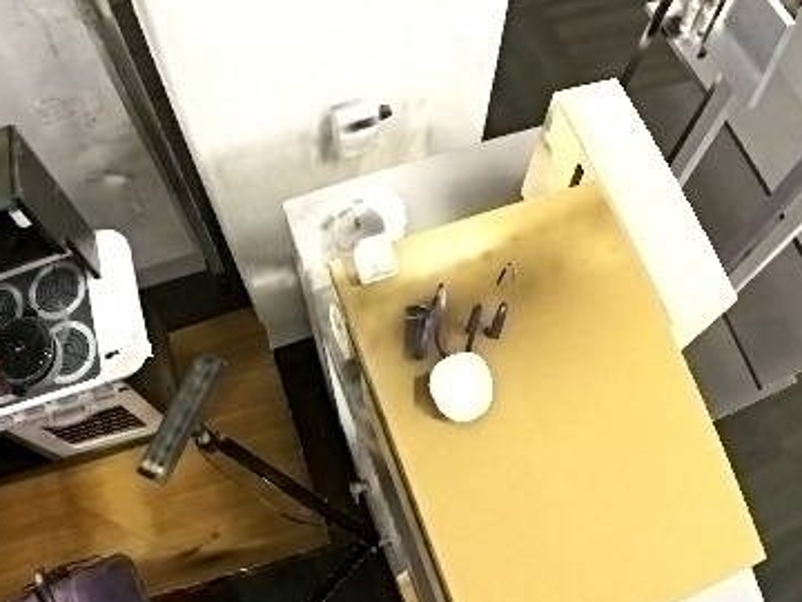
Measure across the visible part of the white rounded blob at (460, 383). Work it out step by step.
Actual size ≈ 6.7 cm
Endpoints: (451, 356), (472, 418)
Size in pixels = sqrt((472 - 451)^2 + (418 - 356)^2) = 65 px
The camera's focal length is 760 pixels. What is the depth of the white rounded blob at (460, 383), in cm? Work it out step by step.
Distance = focal length * actual size / size in pixels = 760 * 6.7 / 65 = 78.3 cm
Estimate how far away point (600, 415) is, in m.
0.764
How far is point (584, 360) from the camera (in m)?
0.782
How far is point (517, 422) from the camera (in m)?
0.762
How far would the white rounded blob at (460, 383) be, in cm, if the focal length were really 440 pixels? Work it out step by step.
Distance = focal length * actual size / size in pixels = 440 * 6.7 / 65 = 45.4 cm
